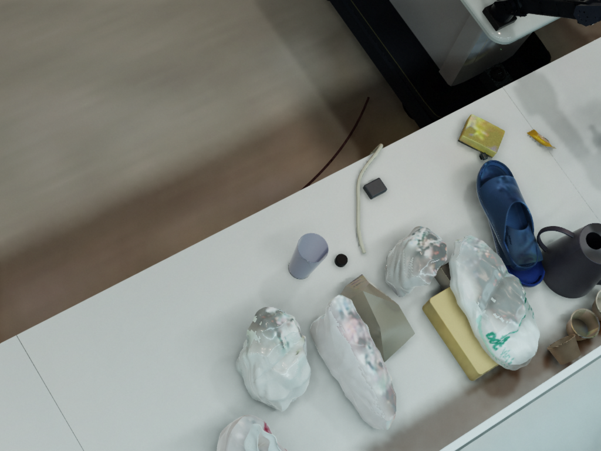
Input: what is distance between the slipper seen at <500, 198> and the yellow block seen at <490, 134>
Reply in plain English.
Output: About 0.22 metres.
Input: Work out whether the white plastic bag seen at <353, 360> or the point at <280, 170> is the more distant one. Reply in plain English.
Output: Looks like the point at <280, 170>.
Input: How far back from the lens is the brown tapered container seen at <578, 319>? Reply in plain English.
Output: About 2.96 metres.
Input: Kindly provide the distance between the brown tapered container seen at <578, 319> and the translucent plastic bag seen at <409, 261>. Reply in plain English.
Output: roughly 0.48 metres
Input: What's the depth to the slipper seen at <500, 198>? Reply in plain English.
Output: Its depth is about 2.93 metres.
